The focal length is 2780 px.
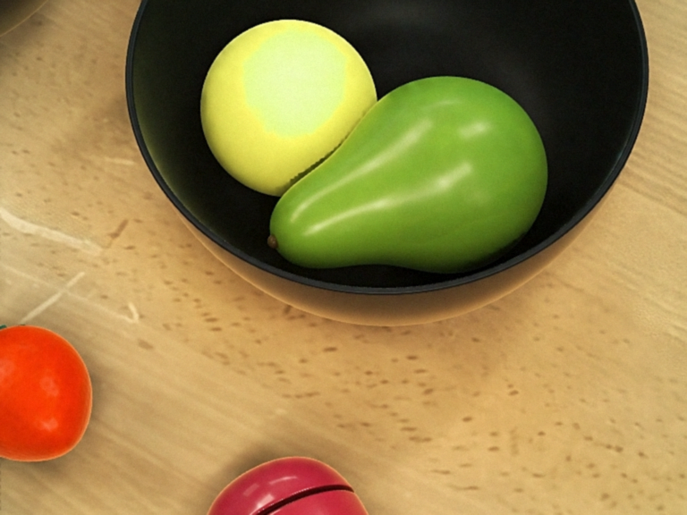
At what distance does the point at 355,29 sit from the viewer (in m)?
0.984

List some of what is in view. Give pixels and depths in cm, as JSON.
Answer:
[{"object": "green fruit", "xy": [443, 184], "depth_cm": 88.8}]

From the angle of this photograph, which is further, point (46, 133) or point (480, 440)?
point (46, 133)

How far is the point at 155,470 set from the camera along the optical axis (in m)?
0.913

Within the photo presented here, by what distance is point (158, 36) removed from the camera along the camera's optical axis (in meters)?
0.934

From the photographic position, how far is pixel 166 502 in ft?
2.978

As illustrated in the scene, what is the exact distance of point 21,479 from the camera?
2.999 ft

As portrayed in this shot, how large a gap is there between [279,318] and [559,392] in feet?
0.321

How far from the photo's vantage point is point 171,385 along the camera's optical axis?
0.928 metres

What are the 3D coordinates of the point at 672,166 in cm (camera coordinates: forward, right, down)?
(95.9, 11.3, -3.1)

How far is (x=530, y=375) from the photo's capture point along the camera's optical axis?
92.3 cm

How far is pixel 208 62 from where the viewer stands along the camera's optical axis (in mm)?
962

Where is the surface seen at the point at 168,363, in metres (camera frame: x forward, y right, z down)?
(0.932, -0.059, 0.036)

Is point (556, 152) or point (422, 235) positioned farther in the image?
point (556, 152)

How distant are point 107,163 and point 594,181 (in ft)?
0.564

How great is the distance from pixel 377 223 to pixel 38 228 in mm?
134

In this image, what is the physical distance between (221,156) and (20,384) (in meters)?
0.108

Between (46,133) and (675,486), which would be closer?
(675,486)
